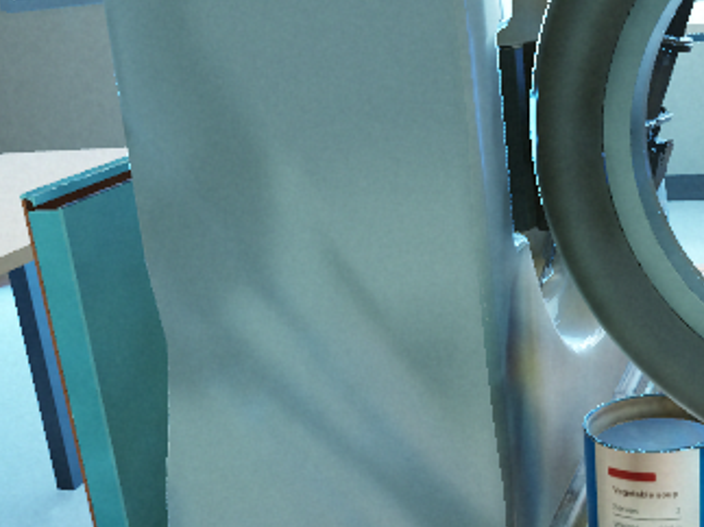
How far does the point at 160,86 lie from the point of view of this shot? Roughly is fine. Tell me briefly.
Its depth is about 45 cm.
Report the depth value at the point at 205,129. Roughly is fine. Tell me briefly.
45 cm or so.
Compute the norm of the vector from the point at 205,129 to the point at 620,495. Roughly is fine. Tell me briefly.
Just about 23 cm.
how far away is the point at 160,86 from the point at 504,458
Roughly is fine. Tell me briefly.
Somewhere around 20 cm.
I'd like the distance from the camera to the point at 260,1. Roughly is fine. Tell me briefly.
Roughly 42 cm from the viewpoint.
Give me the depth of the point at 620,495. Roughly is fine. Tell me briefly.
Its depth is about 48 cm.
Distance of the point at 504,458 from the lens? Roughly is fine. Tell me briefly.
44 cm or so.
